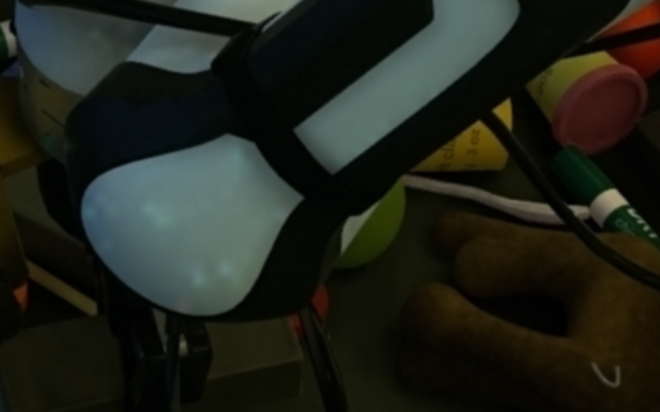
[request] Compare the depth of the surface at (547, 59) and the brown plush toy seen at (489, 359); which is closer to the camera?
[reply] surface at (547, 59)
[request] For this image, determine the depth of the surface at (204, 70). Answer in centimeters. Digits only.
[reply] 94.6
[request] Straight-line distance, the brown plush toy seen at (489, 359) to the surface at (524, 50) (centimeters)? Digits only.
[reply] 48.8
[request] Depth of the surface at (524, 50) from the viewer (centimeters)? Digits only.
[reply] 85.8
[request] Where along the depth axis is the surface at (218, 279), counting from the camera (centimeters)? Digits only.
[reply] 96.4
